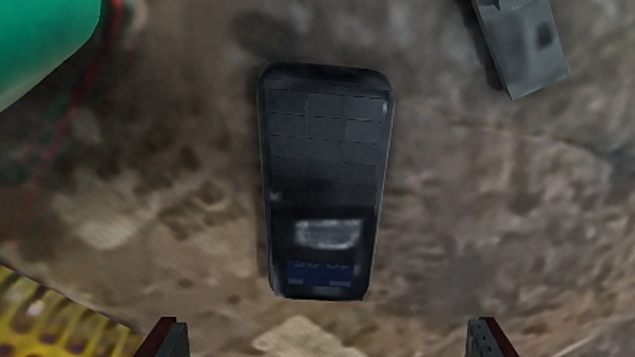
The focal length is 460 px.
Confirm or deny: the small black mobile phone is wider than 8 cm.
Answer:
Nope.
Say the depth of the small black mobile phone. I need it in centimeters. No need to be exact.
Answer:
The camera is 17 cm from the small black mobile phone.
